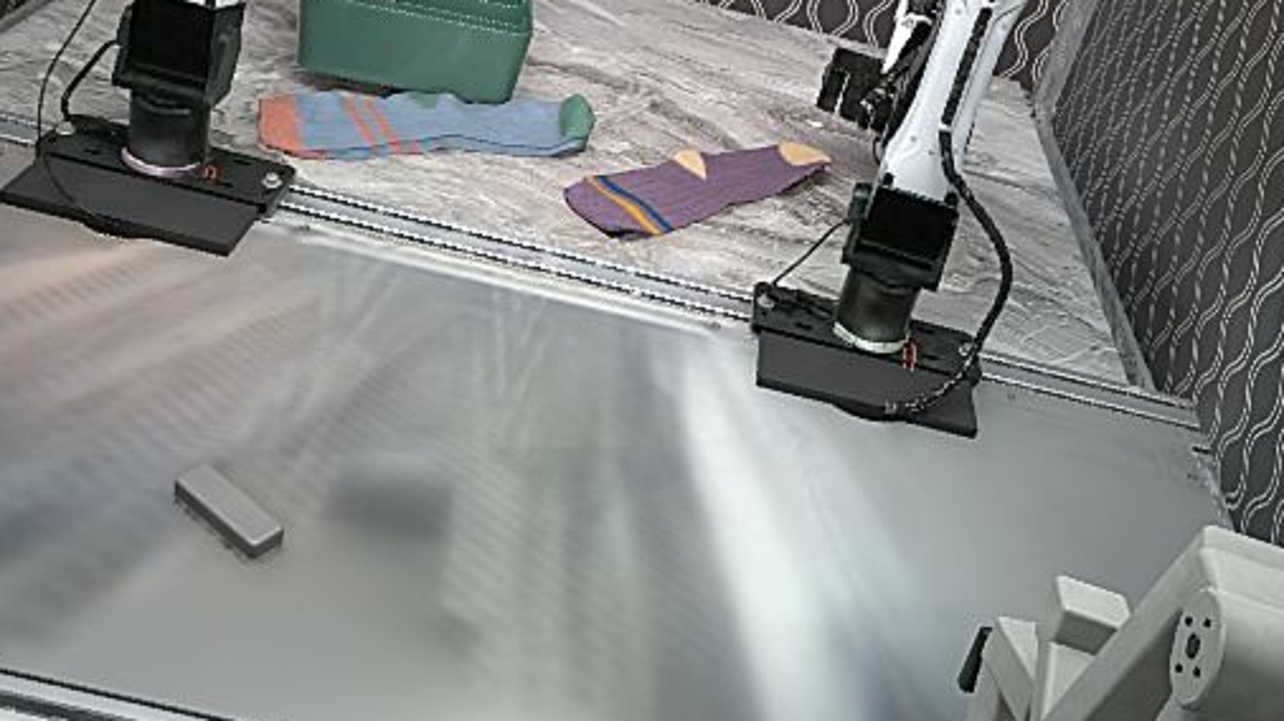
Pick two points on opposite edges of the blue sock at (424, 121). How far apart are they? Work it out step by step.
True size ≈ 32.4 cm
Edge pixels: (258, 121), (596, 121)
Size in the image = 596 - 258 = 338 px
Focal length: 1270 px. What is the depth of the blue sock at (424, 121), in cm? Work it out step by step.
Depth = focal length · true size / size in the image = 1270 · 32.4 / 338 = 121.7 cm
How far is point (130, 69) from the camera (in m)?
1.036
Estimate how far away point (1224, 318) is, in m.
1.098
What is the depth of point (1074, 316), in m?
1.232
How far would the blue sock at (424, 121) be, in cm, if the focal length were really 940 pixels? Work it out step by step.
Depth = focal length · true size / size in the image = 940 · 32.4 / 338 = 90.1 cm
